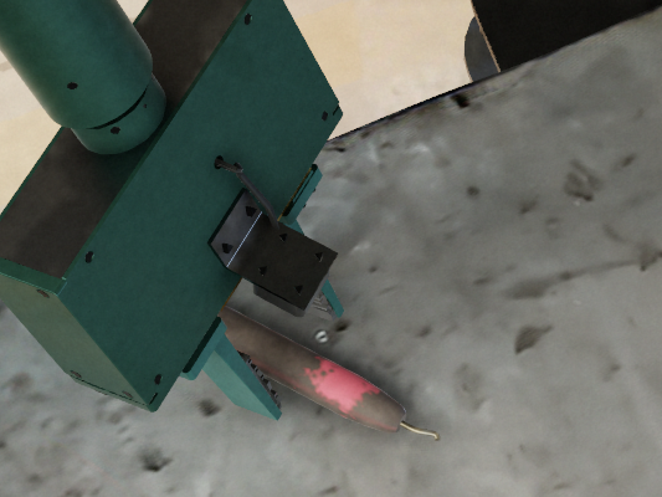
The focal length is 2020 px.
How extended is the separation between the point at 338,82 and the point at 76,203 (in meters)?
1.309

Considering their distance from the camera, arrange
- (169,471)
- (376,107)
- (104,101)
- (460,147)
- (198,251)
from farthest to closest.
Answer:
(376,107) > (460,147) > (169,471) > (198,251) > (104,101)

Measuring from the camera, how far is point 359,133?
3.091 ft

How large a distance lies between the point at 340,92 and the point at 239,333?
115.6 cm

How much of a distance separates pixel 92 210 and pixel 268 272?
0.089m

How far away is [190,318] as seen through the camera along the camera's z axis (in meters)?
0.778

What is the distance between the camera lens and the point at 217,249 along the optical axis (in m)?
0.777

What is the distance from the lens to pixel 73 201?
73.0 cm

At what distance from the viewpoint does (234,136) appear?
0.770 m

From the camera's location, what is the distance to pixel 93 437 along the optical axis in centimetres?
88.5

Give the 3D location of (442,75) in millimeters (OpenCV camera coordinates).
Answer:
(112, -174, 2026)

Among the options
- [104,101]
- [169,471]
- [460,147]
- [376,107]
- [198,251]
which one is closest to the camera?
[104,101]

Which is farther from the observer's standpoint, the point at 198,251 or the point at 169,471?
the point at 169,471

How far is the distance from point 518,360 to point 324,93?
0.536 ft

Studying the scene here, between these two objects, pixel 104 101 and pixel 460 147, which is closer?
pixel 104 101

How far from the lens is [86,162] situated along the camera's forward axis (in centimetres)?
73.9

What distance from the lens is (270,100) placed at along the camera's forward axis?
0.783m

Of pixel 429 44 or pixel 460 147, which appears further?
pixel 429 44

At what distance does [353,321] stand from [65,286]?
22.0 cm

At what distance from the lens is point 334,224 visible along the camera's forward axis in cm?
92.3

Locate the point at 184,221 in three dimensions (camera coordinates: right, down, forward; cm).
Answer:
(-5.5, -1.0, 75.8)

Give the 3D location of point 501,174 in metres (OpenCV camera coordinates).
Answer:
(0.079, -0.034, 0.933)

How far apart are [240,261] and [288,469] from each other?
0.130 meters
